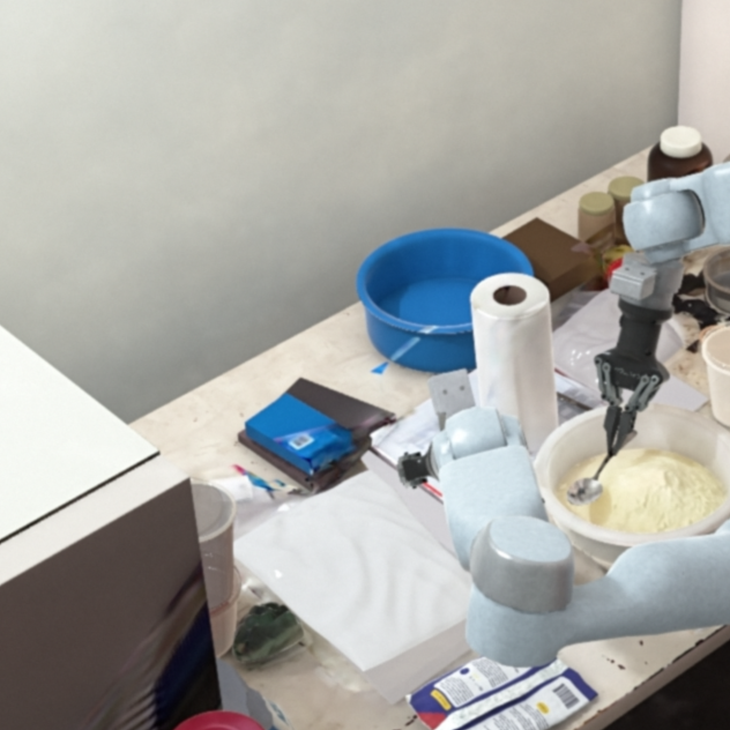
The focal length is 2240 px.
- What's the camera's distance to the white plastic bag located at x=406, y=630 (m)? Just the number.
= 2.67
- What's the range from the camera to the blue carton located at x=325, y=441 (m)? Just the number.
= 2.93
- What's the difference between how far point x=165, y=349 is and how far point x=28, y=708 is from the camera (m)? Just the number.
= 1.11
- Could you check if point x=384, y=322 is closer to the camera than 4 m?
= Yes
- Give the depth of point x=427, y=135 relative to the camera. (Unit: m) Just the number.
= 3.39
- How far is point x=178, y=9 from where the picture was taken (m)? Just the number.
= 3.02
